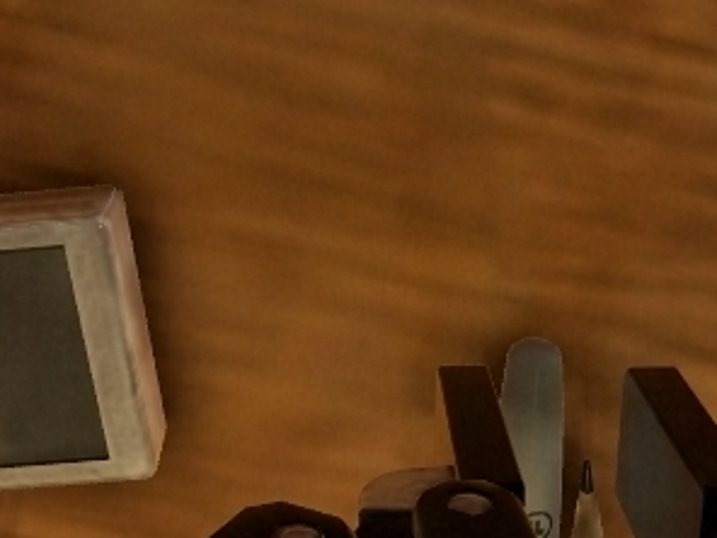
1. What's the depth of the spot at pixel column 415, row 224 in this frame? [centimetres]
The spot at pixel column 415, row 224 sits about 17.6 centimeters away.
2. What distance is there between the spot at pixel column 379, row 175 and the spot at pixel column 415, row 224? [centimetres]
They're about 0.9 centimeters apart.
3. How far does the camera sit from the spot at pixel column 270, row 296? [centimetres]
The camera is 18.0 centimeters from the spot at pixel column 270, row 296.
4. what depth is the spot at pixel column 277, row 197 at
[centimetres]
Maybe 17.4 centimeters.
